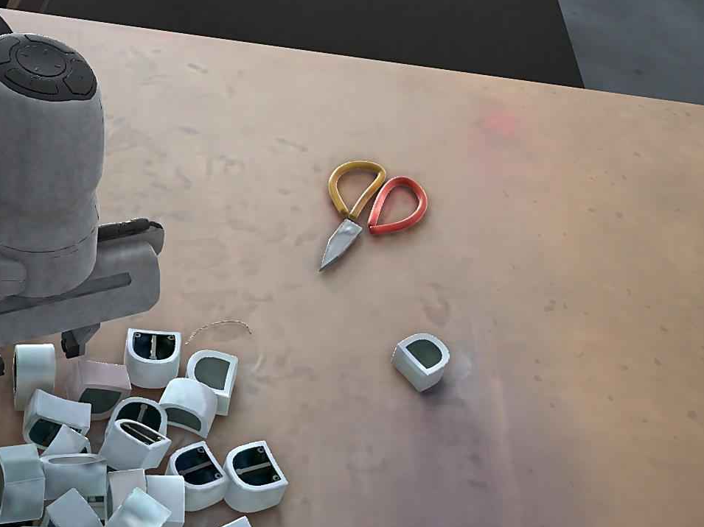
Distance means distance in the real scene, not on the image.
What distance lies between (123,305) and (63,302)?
0.05 m

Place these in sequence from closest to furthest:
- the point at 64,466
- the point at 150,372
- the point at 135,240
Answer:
the point at 64,466 → the point at 135,240 → the point at 150,372

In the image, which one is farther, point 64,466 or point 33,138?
point 64,466

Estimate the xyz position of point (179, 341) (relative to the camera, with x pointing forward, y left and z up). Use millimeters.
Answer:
(939, 152, -68)

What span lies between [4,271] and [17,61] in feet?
0.50

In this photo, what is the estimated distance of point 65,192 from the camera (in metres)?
0.72

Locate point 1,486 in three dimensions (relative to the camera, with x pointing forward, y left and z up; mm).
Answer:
(776, 255, -162)

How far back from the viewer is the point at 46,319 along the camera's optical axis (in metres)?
0.83

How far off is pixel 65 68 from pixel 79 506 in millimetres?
303

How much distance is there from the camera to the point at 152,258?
0.85 metres

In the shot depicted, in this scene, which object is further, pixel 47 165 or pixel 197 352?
pixel 197 352

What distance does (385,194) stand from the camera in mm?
1182

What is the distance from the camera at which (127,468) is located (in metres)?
0.81

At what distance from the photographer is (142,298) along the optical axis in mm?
874

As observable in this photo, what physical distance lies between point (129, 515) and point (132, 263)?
0.710ft

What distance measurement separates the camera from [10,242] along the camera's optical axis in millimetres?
740

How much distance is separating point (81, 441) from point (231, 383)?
0.486 feet

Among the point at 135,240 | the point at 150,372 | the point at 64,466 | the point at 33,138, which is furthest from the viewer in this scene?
the point at 150,372

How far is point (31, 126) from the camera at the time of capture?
0.68m

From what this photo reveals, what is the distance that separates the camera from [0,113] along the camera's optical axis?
67.3 cm

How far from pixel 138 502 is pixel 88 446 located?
0.457 ft

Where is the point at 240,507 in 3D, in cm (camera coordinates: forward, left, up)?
(85.6, 8.9, -19.5)

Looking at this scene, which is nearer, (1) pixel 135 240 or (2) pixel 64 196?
(2) pixel 64 196
